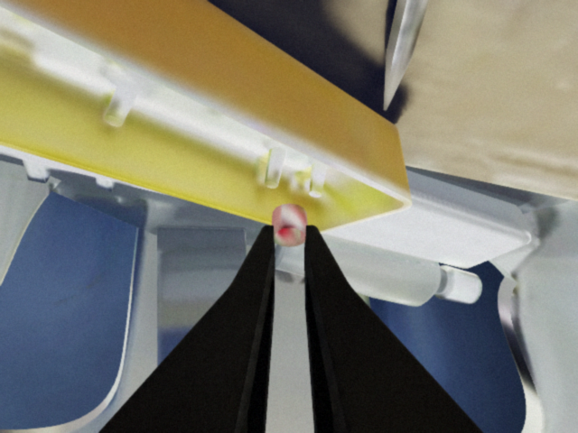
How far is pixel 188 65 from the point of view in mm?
81

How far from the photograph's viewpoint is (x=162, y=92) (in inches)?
4.71

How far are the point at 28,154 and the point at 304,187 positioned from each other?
14.3cm

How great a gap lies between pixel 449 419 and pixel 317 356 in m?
0.05

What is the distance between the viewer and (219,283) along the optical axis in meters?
0.31

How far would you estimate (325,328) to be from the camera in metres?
0.07

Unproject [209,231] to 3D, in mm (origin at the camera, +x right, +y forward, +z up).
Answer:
(-66, 317, -12)

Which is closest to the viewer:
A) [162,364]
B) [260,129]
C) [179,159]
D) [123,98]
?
[162,364]

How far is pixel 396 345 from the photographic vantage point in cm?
6.6

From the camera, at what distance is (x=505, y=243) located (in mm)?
271

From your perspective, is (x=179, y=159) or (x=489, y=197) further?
(x=489, y=197)

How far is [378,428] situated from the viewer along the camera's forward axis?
0.05 meters

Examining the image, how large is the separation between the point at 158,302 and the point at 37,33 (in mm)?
239

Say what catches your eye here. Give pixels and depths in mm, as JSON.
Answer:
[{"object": "small pinkish cap", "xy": [289, 214], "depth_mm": 113}, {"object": "screwdriver", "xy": [398, 41], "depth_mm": 98}]

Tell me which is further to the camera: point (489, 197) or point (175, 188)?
point (489, 197)

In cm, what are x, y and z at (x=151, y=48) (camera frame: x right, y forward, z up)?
(-2.8, 7.6, 3.4)

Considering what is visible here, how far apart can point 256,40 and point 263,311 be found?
68 mm

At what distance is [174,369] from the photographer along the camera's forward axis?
6.1 centimetres
